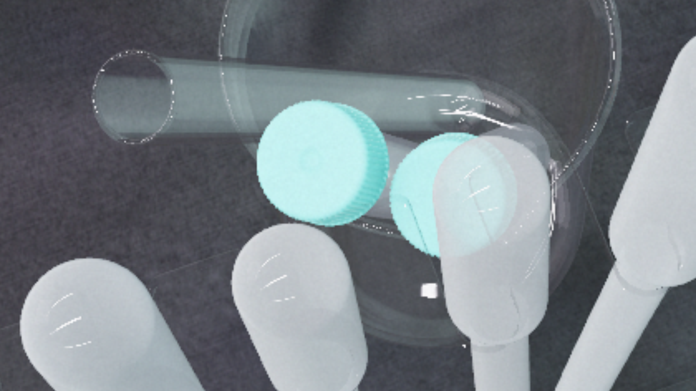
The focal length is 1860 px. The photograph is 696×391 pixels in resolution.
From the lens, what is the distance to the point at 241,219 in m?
0.45

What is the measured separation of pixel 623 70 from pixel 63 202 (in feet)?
0.46

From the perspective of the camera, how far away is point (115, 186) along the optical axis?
45.3cm

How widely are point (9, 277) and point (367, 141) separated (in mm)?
153

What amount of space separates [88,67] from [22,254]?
0.05 m

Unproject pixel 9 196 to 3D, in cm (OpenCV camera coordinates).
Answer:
(-8.2, 0.0, 45.4)

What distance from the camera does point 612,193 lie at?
0.44 metres

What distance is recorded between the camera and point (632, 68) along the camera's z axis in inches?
17.68

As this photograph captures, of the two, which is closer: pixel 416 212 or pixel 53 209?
pixel 416 212

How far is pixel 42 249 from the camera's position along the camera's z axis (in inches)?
17.67

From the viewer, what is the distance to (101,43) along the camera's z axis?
0.47 metres

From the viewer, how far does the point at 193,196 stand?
0.45 meters

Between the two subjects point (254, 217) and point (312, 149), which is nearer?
point (312, 149)

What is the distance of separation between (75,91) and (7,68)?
19mm

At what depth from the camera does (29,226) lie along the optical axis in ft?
1.48

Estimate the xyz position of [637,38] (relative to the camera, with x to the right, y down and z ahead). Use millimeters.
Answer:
(70, -38, 451)

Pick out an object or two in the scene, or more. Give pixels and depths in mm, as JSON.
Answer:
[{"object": "white dropper pipette", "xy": [471, 197], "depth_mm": 206}]
